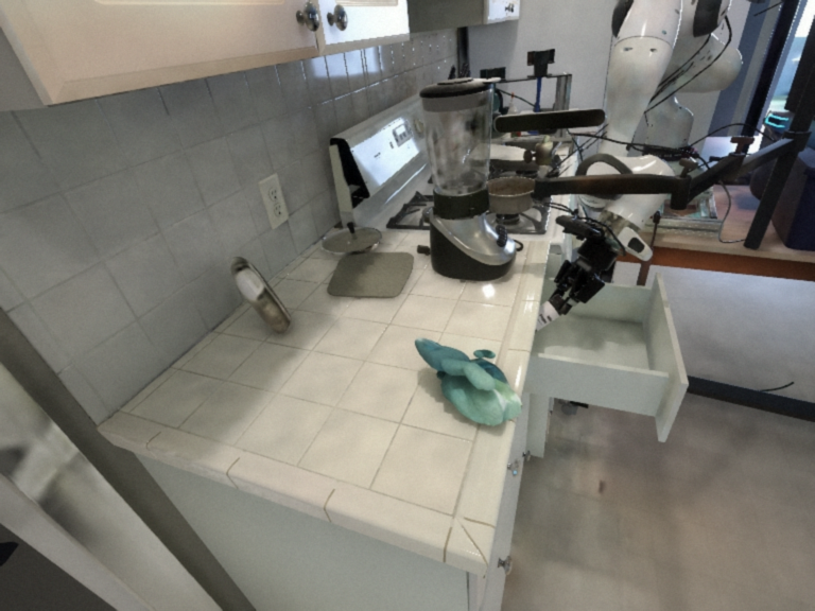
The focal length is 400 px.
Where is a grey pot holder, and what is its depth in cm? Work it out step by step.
Position in the image: (388, 274)
Edge pixels: (333, 274), (410, 274)
Apparent span = 410 - 333 = 77 px
Real span ≈ 18.8 cm
Depth = focal length × real span / apparent span = 400 × 18.8 / 77 = 97.7 cm
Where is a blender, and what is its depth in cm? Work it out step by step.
Position in the image: (495, 249)
Edge pixels: (429, 243), (516, 250)
Apparent span = √((516 - 429)² + (250 - 243)²) = 87 px
Real span ≈ 19.0 cm
Depth = focal length × real span / apparent span = 400 × 19.0 / 87 = 87.4 cm
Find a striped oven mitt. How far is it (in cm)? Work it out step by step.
Position in the image: (257, 287)
Edge pixels: (232, 258), (287, 330)
Apparent span = √((287 - 232)² + (330 - 258)²) = 91 px
Real span ≈ 17.0 cm
Depth = focal length × real span / apparent span = 400 × 17.0 / 91 = 74.7 cm
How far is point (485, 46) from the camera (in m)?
2.13
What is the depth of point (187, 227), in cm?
75.8
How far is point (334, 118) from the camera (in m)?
1.17
